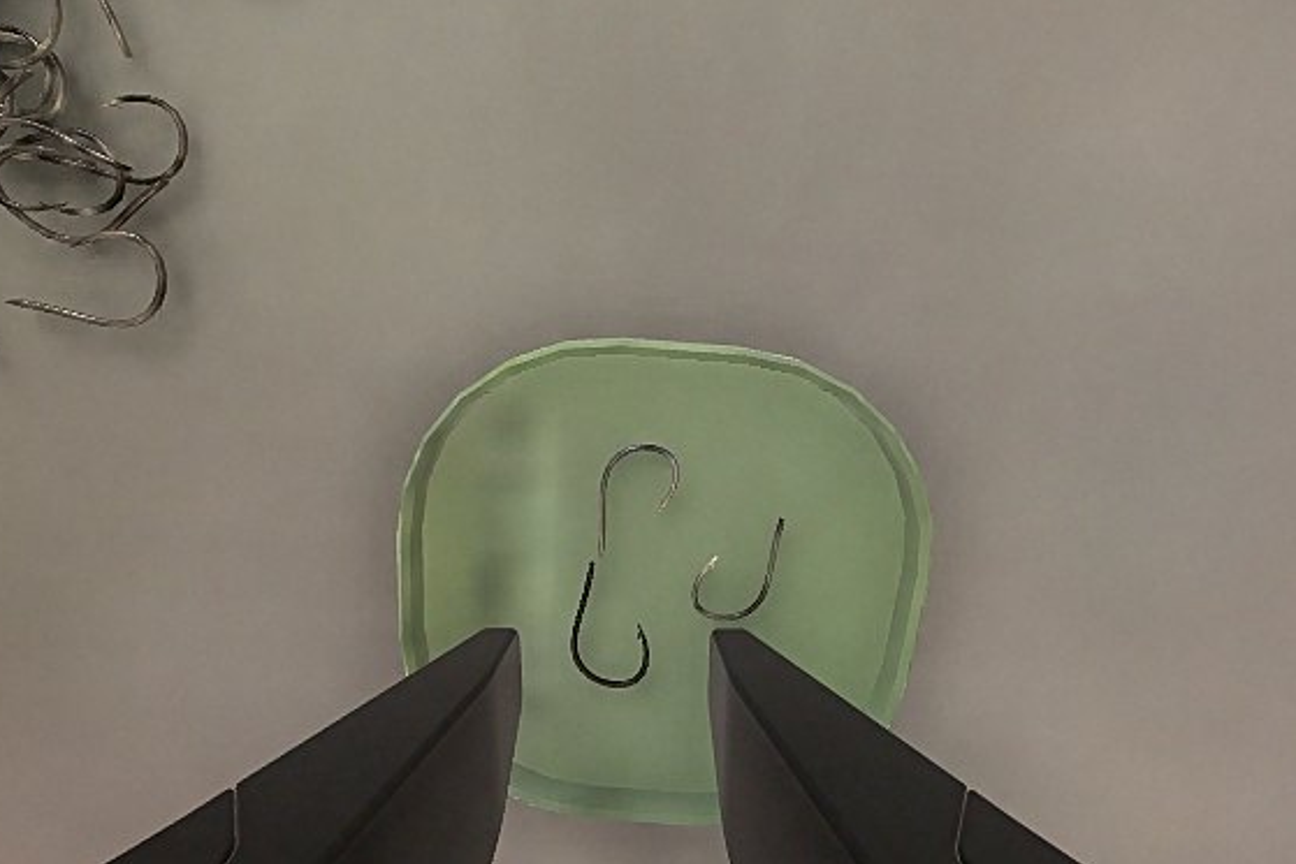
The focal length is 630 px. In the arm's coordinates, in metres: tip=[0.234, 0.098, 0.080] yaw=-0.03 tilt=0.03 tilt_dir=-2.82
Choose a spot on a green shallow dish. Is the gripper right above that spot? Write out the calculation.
Green shallow dish: at (471, 557)
Where the gripper would land: (618, 631)
Gap right in the picture ≈ -0.019 m
Gap up in the picture ≈ 0.011 m
Picture right, in the arm's axes = (cos(yaw), sin(yaw)) = (cos(-0.03), sin(-0.03)) = (1.000, -0.030)
Picture up, in the arm's axes = (-sin(yaw), cos(yaw)) = (0.030, 1.000)
Move = gap right × picture right + gap up × picture up = -0.019 × (1.000, -0.030) + 0.011 × (0.030, 1.000) = (-0.019, 0.012) m
Target = tip + move = (0.234, 0.098) + (-0.019, 0.012) = (0.215, 0.110) m
Length of the move = √((-0.019)² + 0.012²) = 0.022 m
Lined up (within 0.02 m)? 0.022 ≥ 0.02, so no
